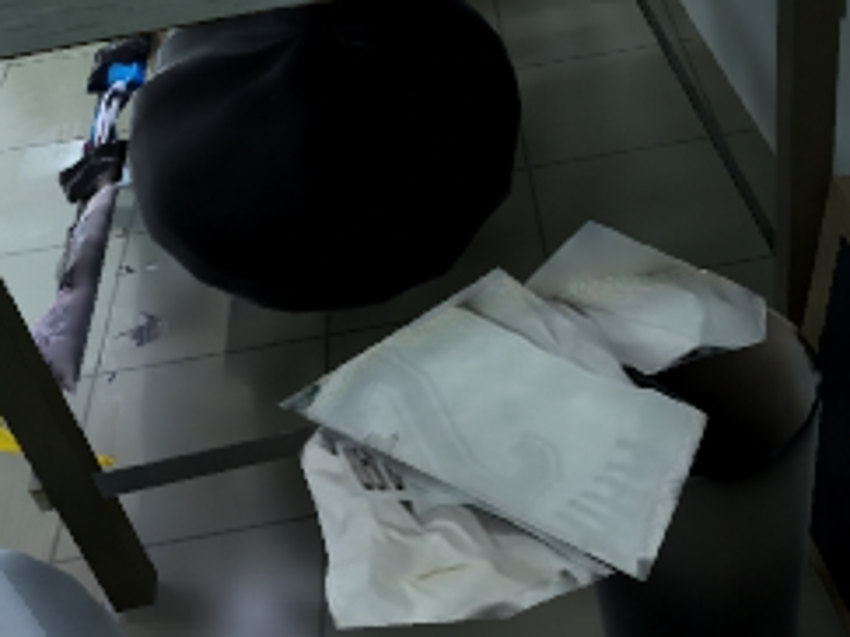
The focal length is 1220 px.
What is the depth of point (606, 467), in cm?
80.7
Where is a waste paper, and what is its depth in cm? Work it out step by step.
Position in the image: (578, 456)
Opposite edges: (464, 489), (551, 308)
Span in pixels = sqrt((551 - 464)**2 + (489 - 308)**2) = 201 px
Actual span ~ 14.8 cm
Depth = focal length * actual span / span in pixels = 1220 * 14.8 / 201 = 89.8 cm
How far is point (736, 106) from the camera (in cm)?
193.9
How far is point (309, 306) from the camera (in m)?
1.373
